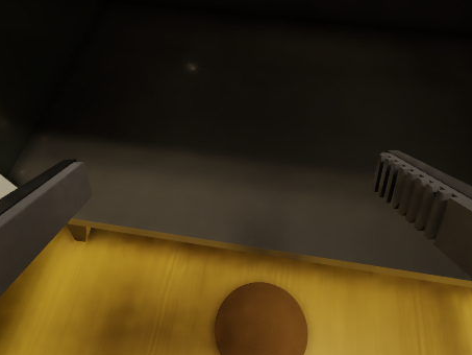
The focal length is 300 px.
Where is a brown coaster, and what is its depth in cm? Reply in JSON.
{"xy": [262, 329], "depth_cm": 31.0}
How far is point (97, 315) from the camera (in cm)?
32.4
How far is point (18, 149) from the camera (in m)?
0.26
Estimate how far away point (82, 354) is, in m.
0.31
